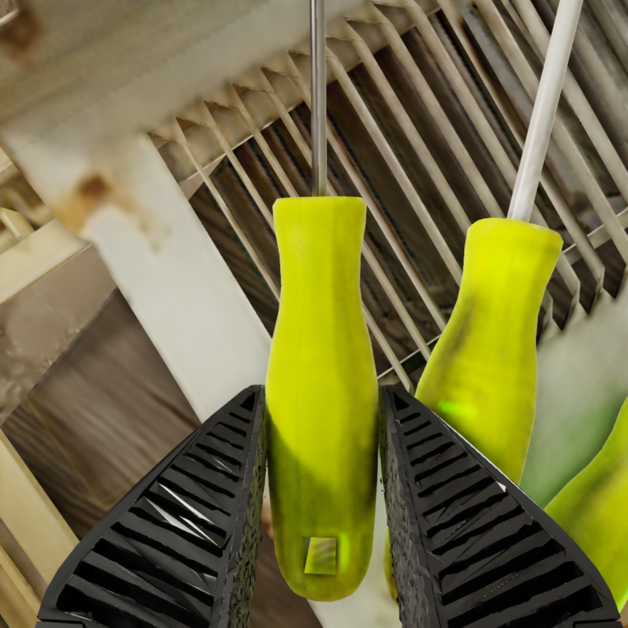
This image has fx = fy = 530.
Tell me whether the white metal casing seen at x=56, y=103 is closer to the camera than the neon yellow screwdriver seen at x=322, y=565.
No.
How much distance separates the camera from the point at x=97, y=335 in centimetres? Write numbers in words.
Seventeen centimetres.
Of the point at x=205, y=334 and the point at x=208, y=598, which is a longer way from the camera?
The point at x=205, y=334.
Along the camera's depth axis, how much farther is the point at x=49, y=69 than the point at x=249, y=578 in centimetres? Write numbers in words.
Four centimetres.
